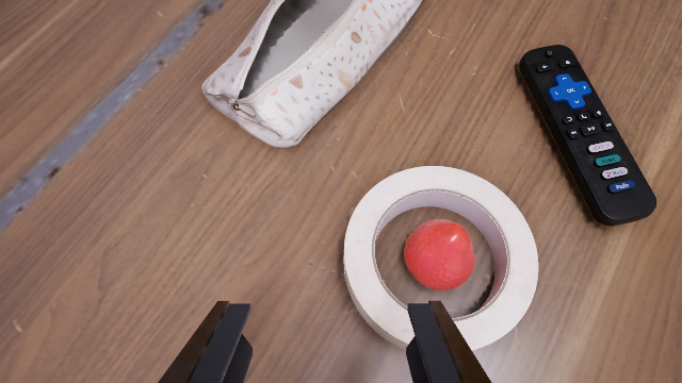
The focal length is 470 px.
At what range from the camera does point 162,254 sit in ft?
0.995

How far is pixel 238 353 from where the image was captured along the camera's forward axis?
159 mm

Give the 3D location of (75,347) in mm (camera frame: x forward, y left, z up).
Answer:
(280, 157, -92)

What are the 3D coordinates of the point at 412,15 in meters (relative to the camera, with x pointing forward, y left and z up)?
(0.380, -0.058, 0.142)

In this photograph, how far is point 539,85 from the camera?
33.6cm

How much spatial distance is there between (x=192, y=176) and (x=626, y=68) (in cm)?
33.5

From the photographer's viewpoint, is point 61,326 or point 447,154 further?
point 447,154

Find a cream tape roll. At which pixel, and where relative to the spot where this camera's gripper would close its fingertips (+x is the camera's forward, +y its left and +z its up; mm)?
[500,218], offset (113, -101, 32)

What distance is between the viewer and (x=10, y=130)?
342mm

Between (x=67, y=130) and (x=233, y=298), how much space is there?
0.179 m

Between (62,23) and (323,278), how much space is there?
30.1cm

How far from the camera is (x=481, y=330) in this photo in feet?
0.851

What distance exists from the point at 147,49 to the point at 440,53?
0.231 meters

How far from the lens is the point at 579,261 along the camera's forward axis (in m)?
0.301

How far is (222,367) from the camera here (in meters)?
0.129

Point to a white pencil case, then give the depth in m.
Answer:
[294,68], 0.313 m

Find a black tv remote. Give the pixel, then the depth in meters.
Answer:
(607, 161), 0.308 meters

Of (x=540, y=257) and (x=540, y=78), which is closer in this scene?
(x=540, y=257)

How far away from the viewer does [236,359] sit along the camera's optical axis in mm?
156

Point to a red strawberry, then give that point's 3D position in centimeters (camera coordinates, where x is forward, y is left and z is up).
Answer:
[428,260], at (26.7, -5.0, -3.9)

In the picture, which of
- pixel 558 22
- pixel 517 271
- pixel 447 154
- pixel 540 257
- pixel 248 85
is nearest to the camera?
pixel 517 271
